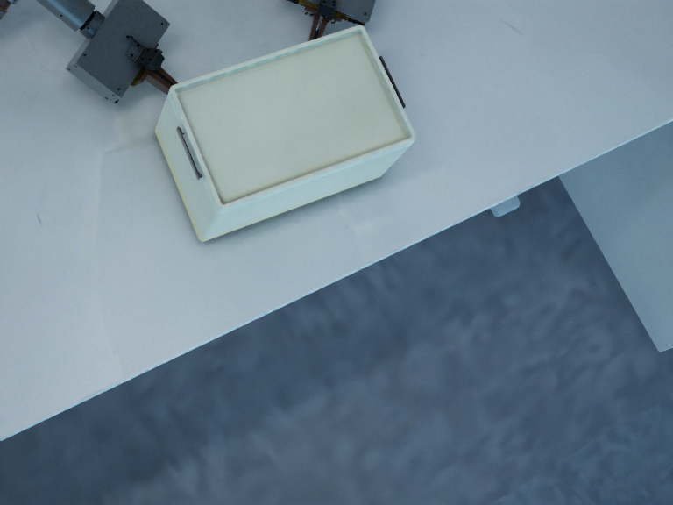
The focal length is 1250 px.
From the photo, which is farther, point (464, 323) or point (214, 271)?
point (464, 323)

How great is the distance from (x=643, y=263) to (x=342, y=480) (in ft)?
2.763

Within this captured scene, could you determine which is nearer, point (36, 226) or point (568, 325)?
point (36, 226)

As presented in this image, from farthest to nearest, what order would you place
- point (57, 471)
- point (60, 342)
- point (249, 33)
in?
point (57, 471) > point (249, 33) > point (60, 342)

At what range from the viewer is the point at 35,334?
179.2cm

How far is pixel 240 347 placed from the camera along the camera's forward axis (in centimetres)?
268.9

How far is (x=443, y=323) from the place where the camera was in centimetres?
282.1

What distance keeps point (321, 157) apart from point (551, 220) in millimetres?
1294

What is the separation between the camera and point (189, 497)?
258.5 cm

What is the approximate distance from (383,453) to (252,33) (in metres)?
1.093

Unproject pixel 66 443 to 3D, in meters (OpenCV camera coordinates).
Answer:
(-0.553, 0.390, 2.549)

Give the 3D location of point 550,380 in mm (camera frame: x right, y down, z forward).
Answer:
(490, 294, 2854)

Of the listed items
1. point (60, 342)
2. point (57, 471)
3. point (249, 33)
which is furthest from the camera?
point (57, 471)

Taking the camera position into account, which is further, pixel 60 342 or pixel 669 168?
pixel 669 168

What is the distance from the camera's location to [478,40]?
209.4cm

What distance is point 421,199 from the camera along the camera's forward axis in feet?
6.552

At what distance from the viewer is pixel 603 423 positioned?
2862mm

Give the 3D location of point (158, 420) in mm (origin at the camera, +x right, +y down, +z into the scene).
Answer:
(-373, 351, 2607)

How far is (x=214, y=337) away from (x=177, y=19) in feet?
1.672

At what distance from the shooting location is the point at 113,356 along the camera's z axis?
1813 mm

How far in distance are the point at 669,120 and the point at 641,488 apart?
3.417 feet

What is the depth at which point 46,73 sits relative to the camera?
1.889 metres

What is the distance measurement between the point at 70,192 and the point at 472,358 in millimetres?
1238
